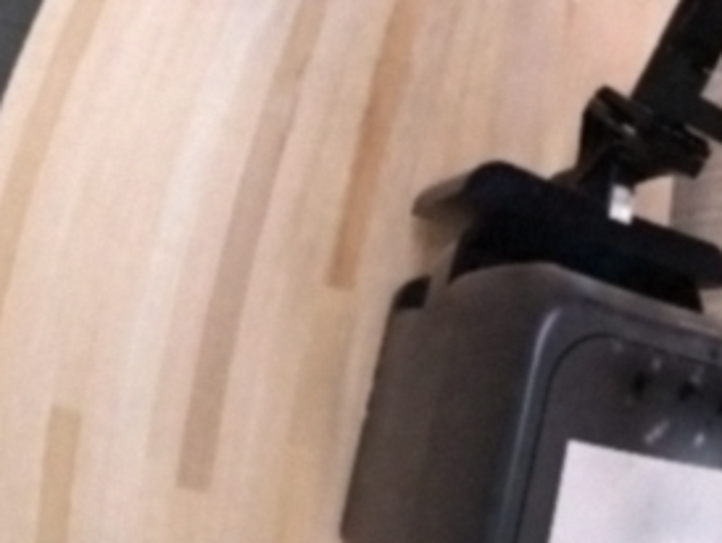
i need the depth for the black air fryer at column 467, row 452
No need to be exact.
The camera sees the black air fryer at column 467, row 452 at a depth of 38 cm.
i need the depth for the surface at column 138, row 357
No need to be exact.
The camera sees the surface at column 138, row 357 at a depth of 61 cm.
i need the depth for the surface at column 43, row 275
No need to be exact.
The camera sees the surface at column 43, row 275 at a depth of 59 cm.
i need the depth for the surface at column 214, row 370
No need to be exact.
The camera sees the surface at column 214, row 370 at a depth of 62 cm.
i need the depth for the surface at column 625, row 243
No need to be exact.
The camera sees the surface at column 625, row 243 at a depth of 54 cm.
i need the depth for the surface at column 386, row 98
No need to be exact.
The camera sees the surface at column 386, row 98 at a depth of 68 cm.
